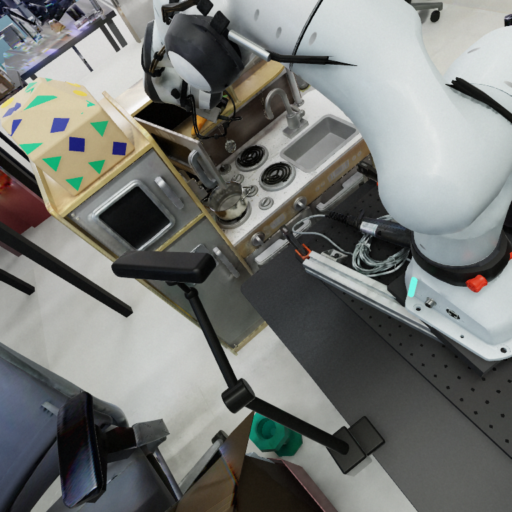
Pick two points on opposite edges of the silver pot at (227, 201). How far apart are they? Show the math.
Real size ~ 12.6 cm
Edges: (215, 213), (242, 186)
Size in the image = sqrt((242 - 215)**2 + (213 - 186)**2) = 38 px
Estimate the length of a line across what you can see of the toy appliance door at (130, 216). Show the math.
Real size ~ 24.8 cm
Edges: (99, 241), (177, 180)
Size in the image = sqrt((177 - 99)**2 + (241 - 180)**2) = 99 px
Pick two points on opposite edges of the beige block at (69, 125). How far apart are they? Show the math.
Real size ~ 18.0 cm
Edges: (30, 159), (98, 102)
Size in the image = sqrt((98 - 30)**2 + (159 - 102)**2) = 89 px
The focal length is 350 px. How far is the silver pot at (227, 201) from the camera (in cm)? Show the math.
Depth = focal length * real size / size in the image = 350 * 12.6 / 38 = 116.1 cm
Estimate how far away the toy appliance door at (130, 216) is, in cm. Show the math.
Depth = focal length * real size / size in the image = 350 * 24.8 / 99 = 87.7 cm
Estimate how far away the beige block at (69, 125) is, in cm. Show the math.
Depth = focal length * real size / size in the image = 350 * 18.0 / 89 = 70.8 cm
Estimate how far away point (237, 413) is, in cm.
142.6
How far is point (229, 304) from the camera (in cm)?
132.7
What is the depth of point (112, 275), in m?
2.15
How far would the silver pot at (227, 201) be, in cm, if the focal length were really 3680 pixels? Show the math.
Depth = focal length * real size / size in the image = 3680 * 12.6 / 38 = 1220.2 cm
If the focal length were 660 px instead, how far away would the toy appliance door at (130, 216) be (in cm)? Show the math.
Depth = focal length * real size / size in the image = 660 * 24.8 / 99 = 165.3 cm
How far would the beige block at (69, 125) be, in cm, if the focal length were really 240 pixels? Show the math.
Depth = focal length * real size / size in the image = 240 * 18.0 / 89 = 48.5 cm
